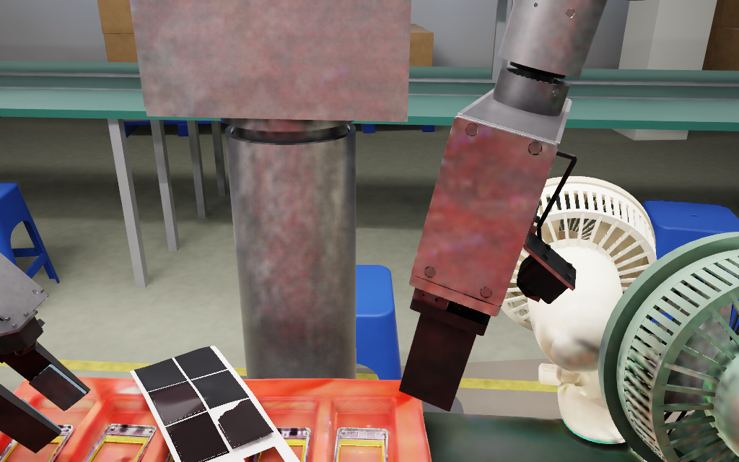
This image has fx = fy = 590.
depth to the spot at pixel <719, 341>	0.427 m
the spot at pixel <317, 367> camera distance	0.768 m
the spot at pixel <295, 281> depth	0.712 m
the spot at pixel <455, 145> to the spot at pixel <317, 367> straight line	0.569 m
